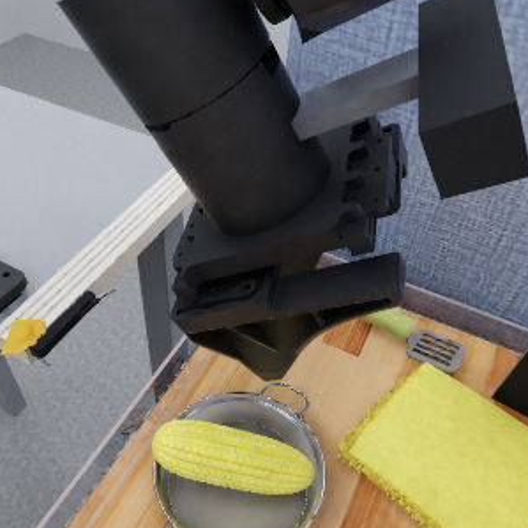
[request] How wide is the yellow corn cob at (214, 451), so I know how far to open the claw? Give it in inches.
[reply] about 1.3in
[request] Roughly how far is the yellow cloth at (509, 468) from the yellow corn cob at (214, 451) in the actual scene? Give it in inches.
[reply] about 7.5in
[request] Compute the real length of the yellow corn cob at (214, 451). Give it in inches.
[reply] about 3.8in
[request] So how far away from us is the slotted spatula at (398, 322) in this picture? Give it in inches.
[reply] about 16.0in
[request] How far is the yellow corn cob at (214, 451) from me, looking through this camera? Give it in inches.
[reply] about 11.7in
